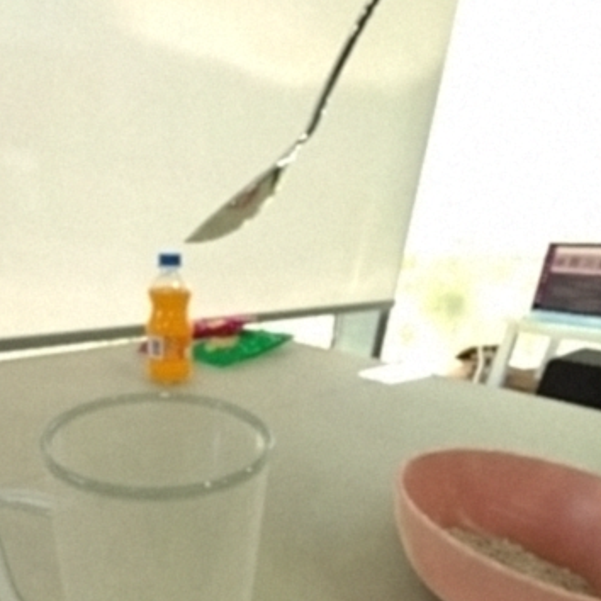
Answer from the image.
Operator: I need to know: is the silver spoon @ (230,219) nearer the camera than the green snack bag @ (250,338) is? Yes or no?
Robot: yes
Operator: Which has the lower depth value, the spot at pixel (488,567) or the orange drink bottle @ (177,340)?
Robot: Between the spot at pixel (488,567) and the orange drink bottle @ (177,340), the lens is nearest to the spot at pixel (488,567).
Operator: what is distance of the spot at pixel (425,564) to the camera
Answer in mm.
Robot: From where the picture was taken, the spot at pixel (425,564) is about 200 millimeters away.
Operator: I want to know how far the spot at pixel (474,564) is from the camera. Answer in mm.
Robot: The picture puts the spot at pixel (474,564) at a depth of 178 millimeters.
